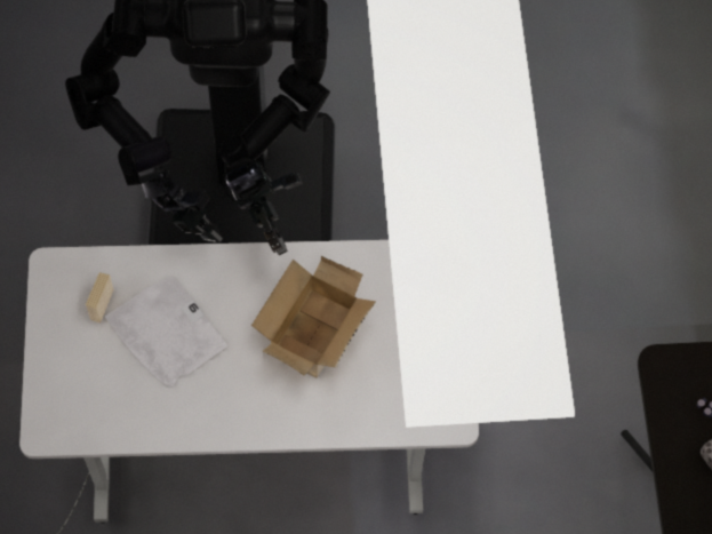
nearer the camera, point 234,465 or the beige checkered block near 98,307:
the beige checkered block near 98,307
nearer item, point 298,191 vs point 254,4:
point 254,4
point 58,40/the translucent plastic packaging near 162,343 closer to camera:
the translucent plastic packaging near 162,343
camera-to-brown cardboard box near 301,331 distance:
459 centimeters
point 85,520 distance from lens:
518 centimeters
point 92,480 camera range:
523 centimeters
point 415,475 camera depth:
510 centimeters
